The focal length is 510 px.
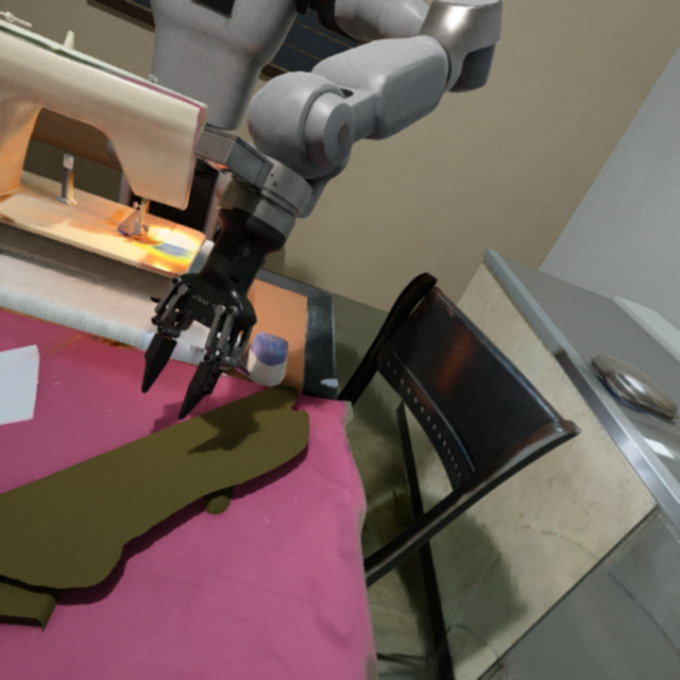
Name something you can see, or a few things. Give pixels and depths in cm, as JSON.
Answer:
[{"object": "black chair", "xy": [452, 390], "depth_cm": 92.3}, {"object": "green fabric garment", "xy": [62, 548], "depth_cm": 39.0}, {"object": "metallic tin", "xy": [617, 371], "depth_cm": 116.2}]

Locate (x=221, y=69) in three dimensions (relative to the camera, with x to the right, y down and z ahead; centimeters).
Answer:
(-21.2, -48.3, 91.2)

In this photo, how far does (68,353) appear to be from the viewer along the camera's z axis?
60.5cm

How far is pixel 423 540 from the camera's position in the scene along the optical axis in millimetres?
785

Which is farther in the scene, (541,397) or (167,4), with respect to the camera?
(167,4)

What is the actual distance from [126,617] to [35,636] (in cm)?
6.0

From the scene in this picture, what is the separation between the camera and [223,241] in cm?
47.6

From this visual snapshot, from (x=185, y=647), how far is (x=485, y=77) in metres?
0.75

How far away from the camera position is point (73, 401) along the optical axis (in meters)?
0.55

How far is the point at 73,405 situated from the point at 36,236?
26.6 cm

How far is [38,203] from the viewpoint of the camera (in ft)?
2.33

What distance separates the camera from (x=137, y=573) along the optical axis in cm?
41.9

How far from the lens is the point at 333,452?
2.059 feet

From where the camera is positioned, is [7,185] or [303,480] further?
[7,185]

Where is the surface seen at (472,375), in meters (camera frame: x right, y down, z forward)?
(0.235, 0.063, 0.907)

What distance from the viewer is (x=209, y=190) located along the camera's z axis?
1038 millimetres

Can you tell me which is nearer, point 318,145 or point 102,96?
point 318,145

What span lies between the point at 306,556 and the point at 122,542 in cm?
17.0
